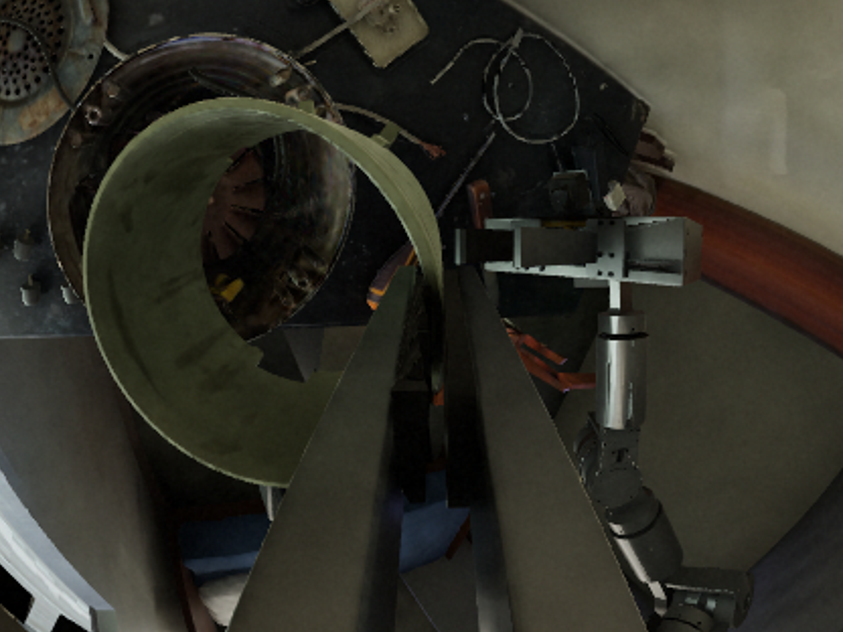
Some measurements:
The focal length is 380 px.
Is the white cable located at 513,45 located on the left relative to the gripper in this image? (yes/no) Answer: no
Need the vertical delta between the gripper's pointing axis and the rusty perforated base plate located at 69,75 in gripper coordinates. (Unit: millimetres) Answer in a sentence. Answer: Measured in the wrist cam image, the rusty perforated base plate located at 69,75's vertical distance from the end effector's aim line is 143 millimeters up.
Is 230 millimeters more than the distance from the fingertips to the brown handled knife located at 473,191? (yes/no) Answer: no
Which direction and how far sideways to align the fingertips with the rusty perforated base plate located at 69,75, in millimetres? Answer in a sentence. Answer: Centering the tool tip on the rusty perforated base plate located at 69,75 calls for a sideways translation of 299 millimeters to the left.
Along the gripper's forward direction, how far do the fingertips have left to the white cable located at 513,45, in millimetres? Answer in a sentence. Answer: The forward distance from the fingertips along the gripper's pointing direction to the white cable located at 513,45 is 378 millimeters.
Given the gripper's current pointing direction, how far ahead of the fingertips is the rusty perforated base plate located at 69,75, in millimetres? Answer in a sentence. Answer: For the fingertips to be even with the rusty perforated base plate located at 69,75, the arm must advance 144 millimeters.
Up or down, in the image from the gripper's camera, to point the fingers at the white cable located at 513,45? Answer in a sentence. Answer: Per the wrist feed, pointing the jaws at the white cable located at 513,45 needs a move up.
